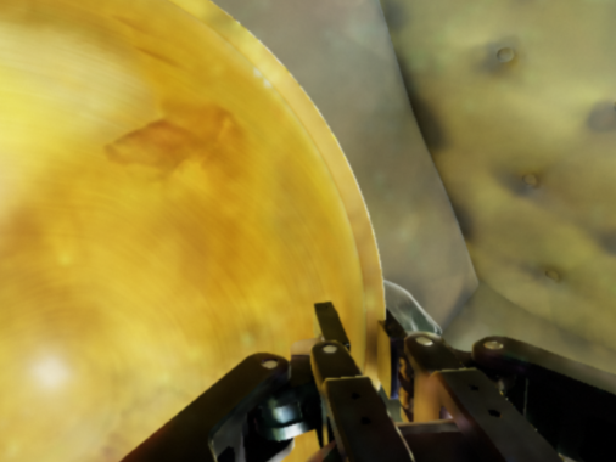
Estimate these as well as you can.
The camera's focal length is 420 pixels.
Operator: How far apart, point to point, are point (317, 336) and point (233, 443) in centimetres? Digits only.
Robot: 6.9
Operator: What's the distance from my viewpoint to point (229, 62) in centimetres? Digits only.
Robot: 16.2
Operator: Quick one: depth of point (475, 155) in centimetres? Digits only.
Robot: 55.1
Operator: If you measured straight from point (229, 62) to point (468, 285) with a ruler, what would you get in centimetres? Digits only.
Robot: 59.1
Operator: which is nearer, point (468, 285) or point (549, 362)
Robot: point (549, 362)
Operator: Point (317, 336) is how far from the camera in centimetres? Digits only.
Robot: 16.1
